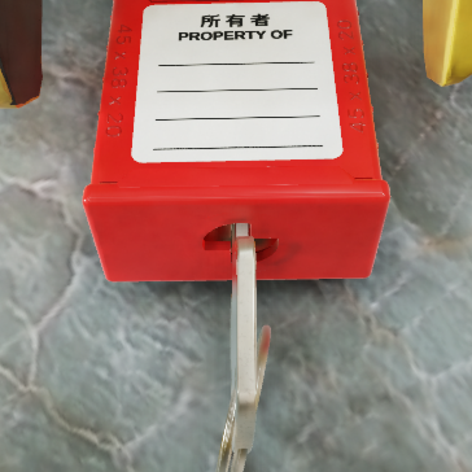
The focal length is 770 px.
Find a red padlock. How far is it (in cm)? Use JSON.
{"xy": [179, 110], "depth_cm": 10.2}
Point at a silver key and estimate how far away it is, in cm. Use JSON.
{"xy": [243, 306], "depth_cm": 8.4}
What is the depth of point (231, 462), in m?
0.11
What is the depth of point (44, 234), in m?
0.12
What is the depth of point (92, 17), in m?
0.14
